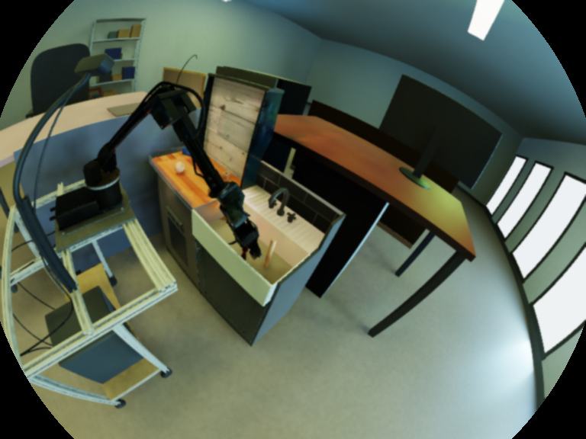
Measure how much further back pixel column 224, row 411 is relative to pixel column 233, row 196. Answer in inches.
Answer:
5.7 in
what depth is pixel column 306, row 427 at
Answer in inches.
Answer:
22.6 in
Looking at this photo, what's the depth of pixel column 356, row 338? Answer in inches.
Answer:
38.4 in
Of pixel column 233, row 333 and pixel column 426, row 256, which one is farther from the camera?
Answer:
pixel column 426, row 256
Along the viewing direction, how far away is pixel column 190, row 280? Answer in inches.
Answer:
37.7 in
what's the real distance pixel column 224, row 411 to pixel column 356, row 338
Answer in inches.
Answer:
29.1 in
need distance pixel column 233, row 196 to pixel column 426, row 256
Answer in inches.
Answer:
78.9 in
